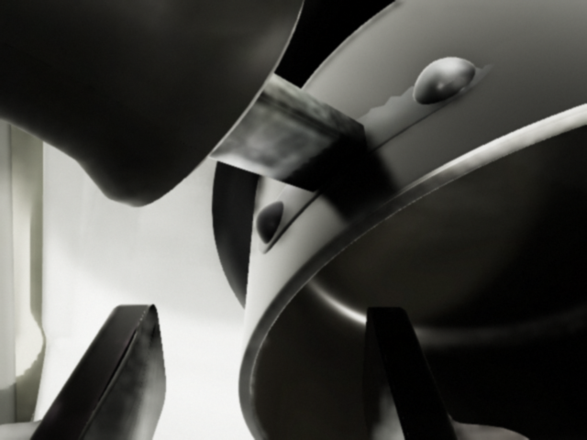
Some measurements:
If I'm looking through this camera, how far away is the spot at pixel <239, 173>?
Roughly 14.8 cm.

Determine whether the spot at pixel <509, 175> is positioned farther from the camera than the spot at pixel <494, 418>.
No

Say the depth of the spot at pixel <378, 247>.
It's roughly 15.4 cm from the lens.

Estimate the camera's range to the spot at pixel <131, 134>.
Maybe 4.4 cm.

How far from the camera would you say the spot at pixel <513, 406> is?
It's roughly 16.5 cm from the lens.

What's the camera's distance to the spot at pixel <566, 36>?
It's roughly 6.1 cm from the lens.

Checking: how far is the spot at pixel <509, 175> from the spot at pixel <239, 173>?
Approximately 7.9 cm.

